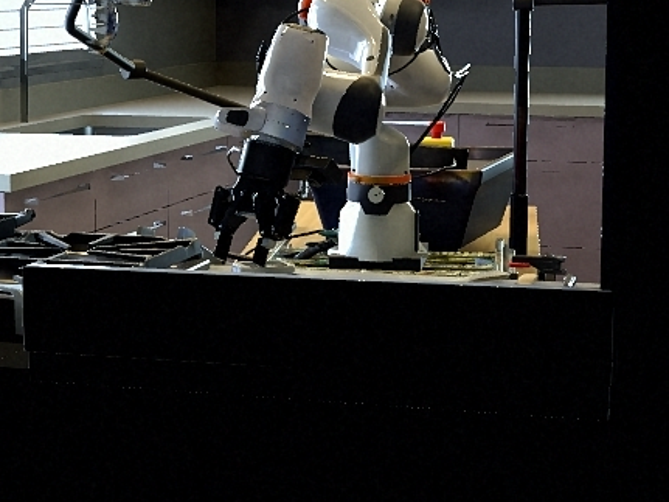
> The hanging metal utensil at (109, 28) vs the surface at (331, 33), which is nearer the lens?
hanging metal utensil at (109, 28)
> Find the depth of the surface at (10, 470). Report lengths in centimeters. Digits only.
217
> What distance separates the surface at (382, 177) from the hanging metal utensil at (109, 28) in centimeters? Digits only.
104
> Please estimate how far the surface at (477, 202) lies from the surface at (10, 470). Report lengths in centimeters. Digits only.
153
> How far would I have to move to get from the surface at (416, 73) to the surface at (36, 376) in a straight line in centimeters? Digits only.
128
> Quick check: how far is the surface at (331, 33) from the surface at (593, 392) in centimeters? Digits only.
98
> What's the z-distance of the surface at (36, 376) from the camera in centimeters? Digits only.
211
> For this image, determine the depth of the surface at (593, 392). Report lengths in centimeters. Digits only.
194
